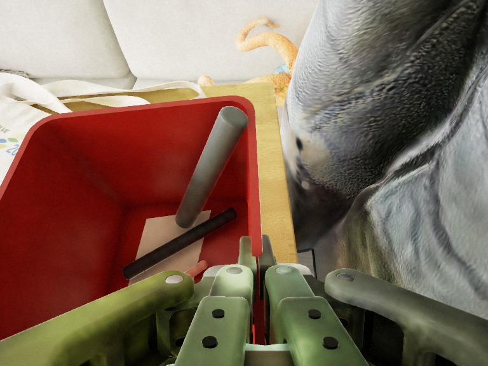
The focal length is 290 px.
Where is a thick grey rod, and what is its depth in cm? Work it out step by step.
Location: (218, 159)
Opposite edges: (198, 162), (221, 173)
Size in pixels = sqrt((221 - 198)^2 + (173 - 162)^2) = 25 px
Real size ≈ 1.5 cm
Depth = focal length * real size / size in pixels = 290 * 1.5 / 25 = 17.4 cm
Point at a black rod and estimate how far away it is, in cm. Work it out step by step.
Location: (189, 236)
Opposite edges: (123, 275), (235, 211)
Size in pixels = sqrt((235 - 123)^2 + (275 - 211)^2) = 129 px
Real size ≈ 8.9 cm
Depth = focal length * real size / size in pixels = 290 * 8.9 / 129 = 20.0 cm
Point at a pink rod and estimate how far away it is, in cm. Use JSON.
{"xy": [204, 264], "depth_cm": 19.8}
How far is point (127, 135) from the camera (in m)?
0.18
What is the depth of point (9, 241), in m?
0.14
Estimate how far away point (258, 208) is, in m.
0.12
